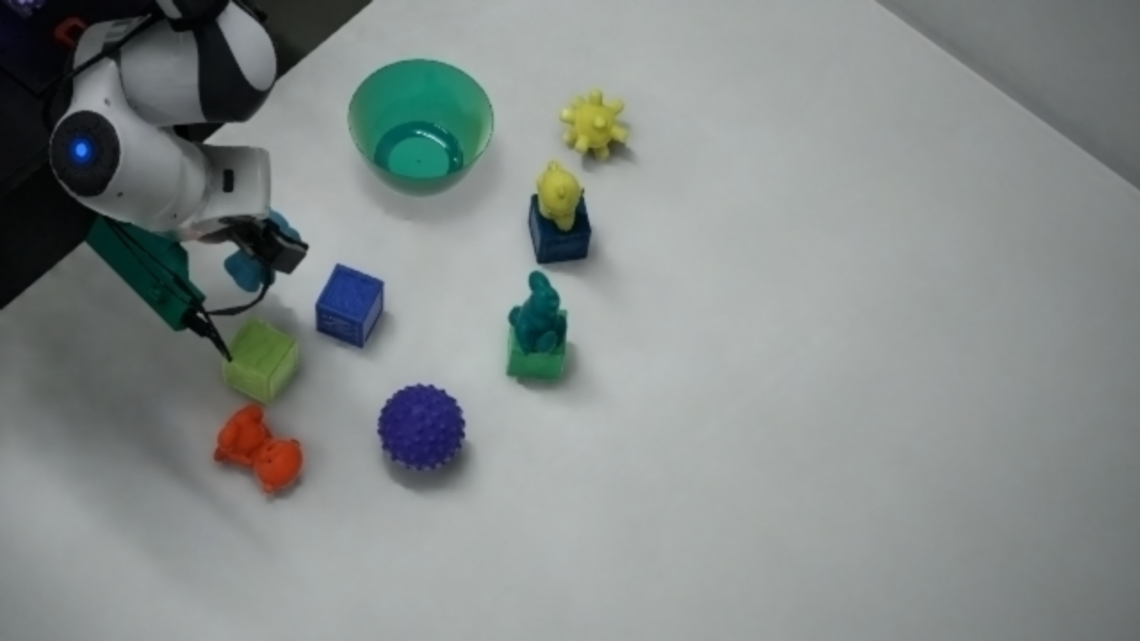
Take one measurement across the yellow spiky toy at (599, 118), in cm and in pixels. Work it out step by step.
Physical size ≈ 7.2 cm
Edge pixels: (575, 144), (619, 99)
Apparent size = √((619 − 575)² + (144 − 99)²) = 63 px
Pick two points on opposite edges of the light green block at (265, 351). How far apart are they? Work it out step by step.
Physical size ≈ 7.3 cm
Edge pixels: (244, 391), (277, 329)
Apparent size = √((277 − 244)² + (391 − 329)²) = 70 px
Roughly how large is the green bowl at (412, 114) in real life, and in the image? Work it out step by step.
Physical size ≈ 15.3 cm
Edge pixels: (370, 75), (470, 174)
Apparent size = √((470 − 370)² + (174 − 75)²) = 141 px
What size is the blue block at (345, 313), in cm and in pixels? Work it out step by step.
Physical size ≈ 7.4 cm
Edge pixels: (336, 337), (362, 272)
Apparent size = √((362 − 336)² + (337 − 272)²) = 70 px
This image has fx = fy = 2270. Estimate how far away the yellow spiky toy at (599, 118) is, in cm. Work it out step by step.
Distance from the camera = focal length × physical size / apparent size = 2270 × 7.2 / 63 = 259.4 cm
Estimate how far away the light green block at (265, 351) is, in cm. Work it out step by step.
Distance from the camera = focal length × physical size / apparent size = 2270 × 7.3 / 70 = 236.7 cm
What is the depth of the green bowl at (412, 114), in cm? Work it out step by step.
Distance from the camera = focal length × physical size / apparent size = 2270 × 15.3 / 141 = 246.3 cm
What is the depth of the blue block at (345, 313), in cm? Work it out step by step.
Distance from the camera = focal length × physical size / apparent size = 2270 × 7.4 / 70 = 240.0 cm
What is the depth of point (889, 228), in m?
2.451
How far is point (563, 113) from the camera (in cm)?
242.6
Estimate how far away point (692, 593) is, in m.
2.219
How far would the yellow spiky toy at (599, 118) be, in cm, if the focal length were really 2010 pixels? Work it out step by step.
Distance from the camera = focal length × physical size / apparent size = 2010 × 7.2 / 63 = 229.7 cm
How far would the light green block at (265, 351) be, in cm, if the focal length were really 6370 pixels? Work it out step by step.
Distance from the camera = focal length × physical size / apparent size = 6370 × 7.3 / 70 = 664.3 cm
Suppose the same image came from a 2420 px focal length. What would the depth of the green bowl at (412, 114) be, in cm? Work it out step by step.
Distance from the camera = focal length × physical size / apparent size = 2420 × 15.3 / 141 = 262.6 cm
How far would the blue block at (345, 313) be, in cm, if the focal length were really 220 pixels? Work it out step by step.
Distance from the camera = focal length × physical size / apparent size = 220 × 7.4 / 70 = 23.3 cm
